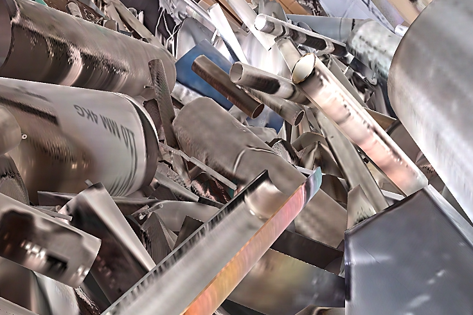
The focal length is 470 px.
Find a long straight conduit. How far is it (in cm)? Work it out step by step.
Location: (342, 112)
Edges: (346, 137), (370, 115)
Size in the image = sqrt((370 - 346)^2 + (137 - 115)^2) = 33 px
Actual size ≈ 2.3 cm
Distance = focal length * actual size / size in the image = 470 * 2.3 / 33 = 32.8 cm
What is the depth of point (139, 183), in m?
0.54
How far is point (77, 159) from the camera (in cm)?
44.1
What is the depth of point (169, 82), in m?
0.77
